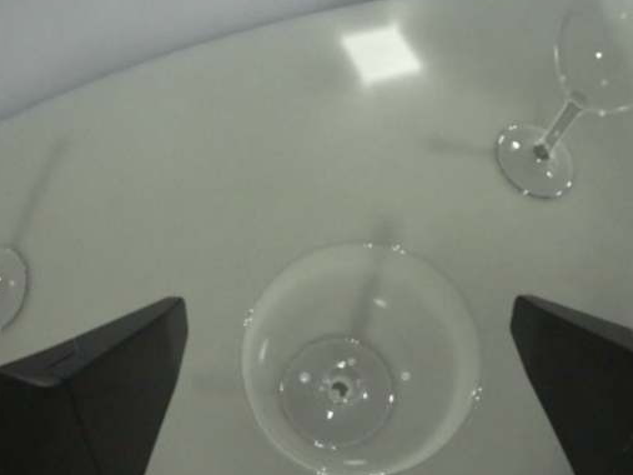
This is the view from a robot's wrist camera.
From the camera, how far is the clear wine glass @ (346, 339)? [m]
0.158 m

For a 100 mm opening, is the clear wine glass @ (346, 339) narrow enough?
yep

